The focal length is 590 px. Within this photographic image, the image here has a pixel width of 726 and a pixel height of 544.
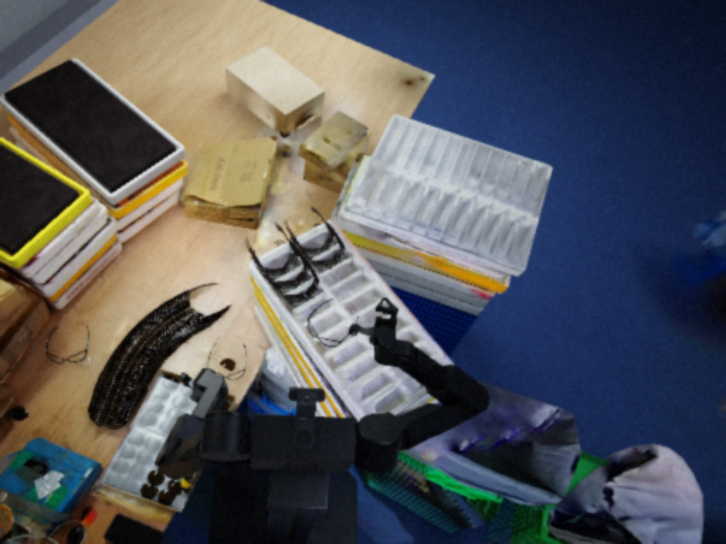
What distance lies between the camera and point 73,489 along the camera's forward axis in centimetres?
183.0

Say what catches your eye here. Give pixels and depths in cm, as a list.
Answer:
- brown cardboard box (237, 186): 253.9 cm
- empty plastic tray (426, 208): 222.5 cm
- blue box (23, 473): 183.0 cm

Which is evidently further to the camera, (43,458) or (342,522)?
(342,522)

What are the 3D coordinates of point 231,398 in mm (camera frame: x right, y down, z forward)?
(-481, 466, 2155)

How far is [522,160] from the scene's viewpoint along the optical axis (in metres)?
2.42

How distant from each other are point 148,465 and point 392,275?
114.0 cm

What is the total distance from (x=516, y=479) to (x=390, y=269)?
92.5 centimetres

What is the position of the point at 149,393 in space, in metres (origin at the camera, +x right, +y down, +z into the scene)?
(-0.763, 0.433, 2.099)

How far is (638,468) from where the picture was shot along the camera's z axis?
2395mm

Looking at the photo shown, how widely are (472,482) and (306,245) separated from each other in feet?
3.52

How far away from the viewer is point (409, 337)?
2015 millimetres

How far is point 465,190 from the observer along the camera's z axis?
2.28m

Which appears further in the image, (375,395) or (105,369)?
(105,369)

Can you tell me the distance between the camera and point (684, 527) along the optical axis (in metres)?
2.29

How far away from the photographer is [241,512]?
2440 mm

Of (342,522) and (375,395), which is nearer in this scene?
(375,395)

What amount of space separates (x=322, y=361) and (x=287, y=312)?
207mm

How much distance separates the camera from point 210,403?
6.093 feet
